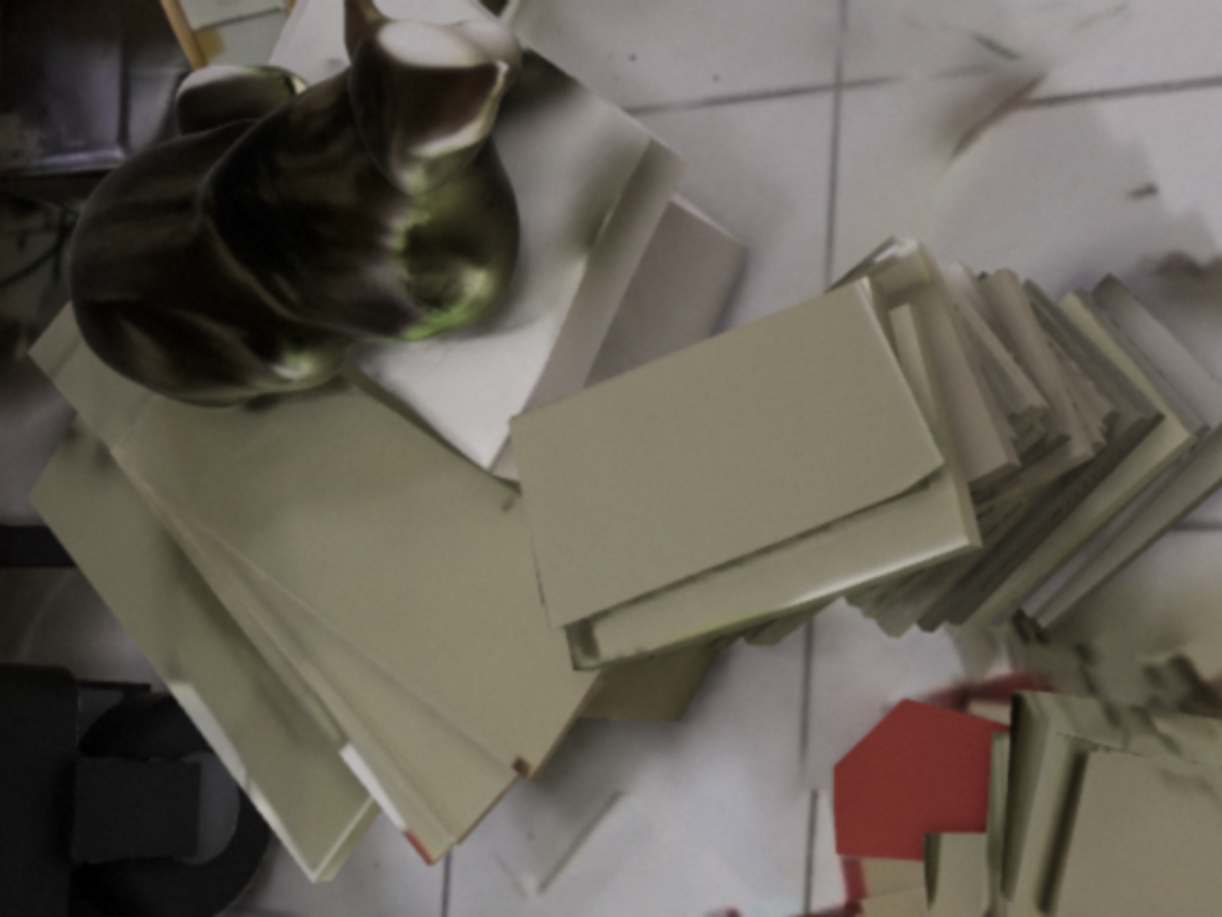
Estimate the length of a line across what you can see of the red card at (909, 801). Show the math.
Actual span ≈ 10.2 cm
Opposite edges: (896, 859), (931, 705)
Span in pixels = sqrt((931 - 896)^2 + (859 - 705)^2) = 158 px
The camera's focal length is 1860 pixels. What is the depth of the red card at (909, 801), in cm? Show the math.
Depth = focal length * actual span / span in pixels = 1860 * 10.2 / 158 = 120.1 cm
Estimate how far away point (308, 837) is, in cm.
117.6
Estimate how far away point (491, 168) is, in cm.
100.9
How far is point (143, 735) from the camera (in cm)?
133.1
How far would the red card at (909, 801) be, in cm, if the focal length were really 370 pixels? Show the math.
Depth = focal length * actual span / span in pixels = 370 * 10.2 / 158 = 23.9 cm
